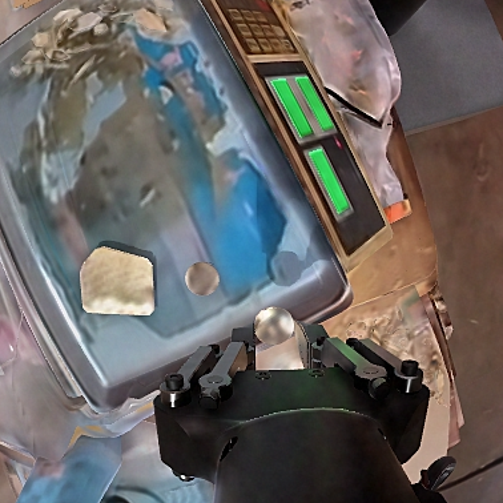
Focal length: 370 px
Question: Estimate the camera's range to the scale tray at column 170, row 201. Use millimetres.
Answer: around 268 mm

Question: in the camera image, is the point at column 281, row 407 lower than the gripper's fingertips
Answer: yes

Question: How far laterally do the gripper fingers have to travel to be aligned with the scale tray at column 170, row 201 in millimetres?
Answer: left by 72 mm

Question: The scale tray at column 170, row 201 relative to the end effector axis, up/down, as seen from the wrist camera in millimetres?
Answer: up by 76 mm

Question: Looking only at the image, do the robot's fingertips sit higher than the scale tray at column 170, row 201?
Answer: no

